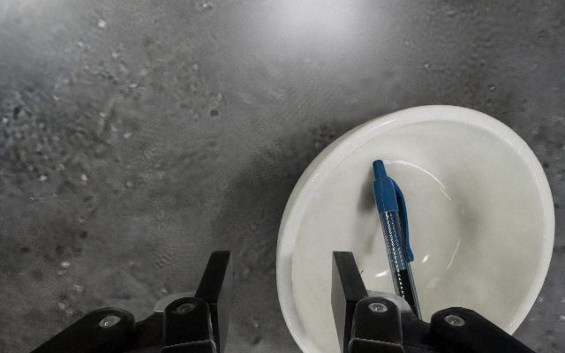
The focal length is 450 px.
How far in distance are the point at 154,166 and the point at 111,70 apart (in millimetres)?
48

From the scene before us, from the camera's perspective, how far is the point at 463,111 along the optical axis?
0.179 metres

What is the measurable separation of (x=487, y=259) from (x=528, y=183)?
0.167ft

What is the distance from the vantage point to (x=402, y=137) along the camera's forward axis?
0.223 meters

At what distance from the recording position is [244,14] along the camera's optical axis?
211mm

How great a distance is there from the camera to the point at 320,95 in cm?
22.9

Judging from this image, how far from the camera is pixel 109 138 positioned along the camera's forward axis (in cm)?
20.9

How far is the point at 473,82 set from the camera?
248 mm

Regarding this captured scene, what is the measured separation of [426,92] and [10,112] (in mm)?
205

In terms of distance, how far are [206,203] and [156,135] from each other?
0.137 feet

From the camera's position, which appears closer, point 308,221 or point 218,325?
point 218,325

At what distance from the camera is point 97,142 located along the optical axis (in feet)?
0.684

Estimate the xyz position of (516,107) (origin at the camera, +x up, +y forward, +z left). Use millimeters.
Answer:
(40, 258, -136)

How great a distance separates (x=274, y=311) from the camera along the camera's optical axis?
25.0cm

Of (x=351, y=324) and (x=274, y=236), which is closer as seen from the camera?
(x=351, y=324)

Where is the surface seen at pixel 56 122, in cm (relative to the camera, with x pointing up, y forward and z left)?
(2.5, 20.2, 10.3)

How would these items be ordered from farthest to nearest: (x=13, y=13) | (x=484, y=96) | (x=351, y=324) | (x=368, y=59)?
(x=484, y=96) > (x=368, y=59) > (x=13, y=13) > (x=351, y=324)
